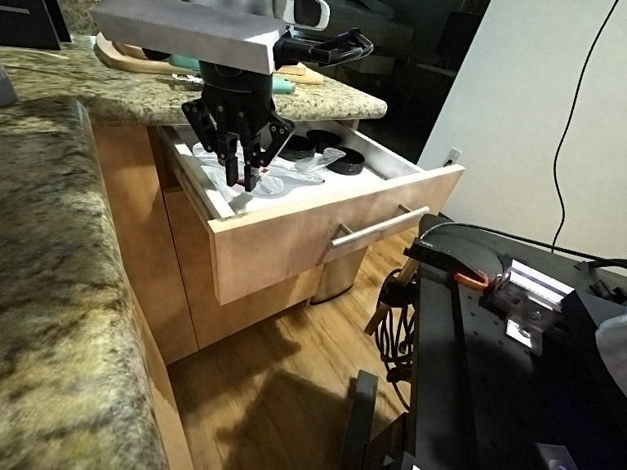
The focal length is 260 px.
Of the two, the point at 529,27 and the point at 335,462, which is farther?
the point at 529,27

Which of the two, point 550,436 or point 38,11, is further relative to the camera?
point 38,11

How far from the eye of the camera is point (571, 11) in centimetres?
109.5

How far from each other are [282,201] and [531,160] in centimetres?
150.0

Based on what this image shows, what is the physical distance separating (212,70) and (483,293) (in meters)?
0.392

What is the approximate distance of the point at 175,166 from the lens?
1.380ft

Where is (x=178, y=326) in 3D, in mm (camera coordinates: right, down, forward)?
(-367, 249, 708)

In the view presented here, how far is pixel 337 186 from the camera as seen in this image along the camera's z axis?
0.518 meters

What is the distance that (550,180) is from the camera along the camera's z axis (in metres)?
1.291

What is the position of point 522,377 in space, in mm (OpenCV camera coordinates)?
(198, 135, 248)

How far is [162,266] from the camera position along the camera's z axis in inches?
22.04

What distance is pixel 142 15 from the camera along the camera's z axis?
17.9 cm

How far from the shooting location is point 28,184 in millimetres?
179

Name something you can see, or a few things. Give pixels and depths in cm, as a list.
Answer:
- cord [581, 255]: 34.6 cm

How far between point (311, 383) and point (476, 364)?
2.590 ft

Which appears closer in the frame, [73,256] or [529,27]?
[73,256]

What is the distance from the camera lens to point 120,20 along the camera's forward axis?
0.592 ft

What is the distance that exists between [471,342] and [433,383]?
64 mm
